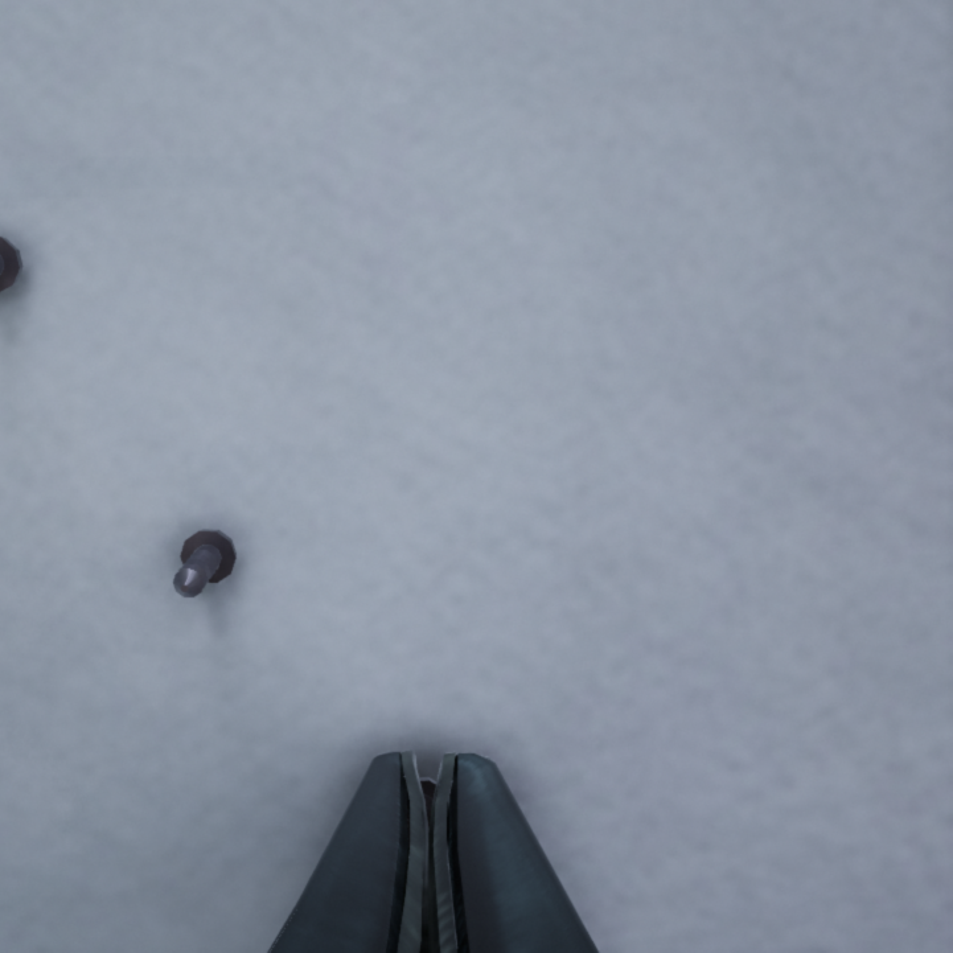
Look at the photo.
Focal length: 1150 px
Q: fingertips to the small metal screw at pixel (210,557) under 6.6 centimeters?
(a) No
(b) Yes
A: (b) Yes
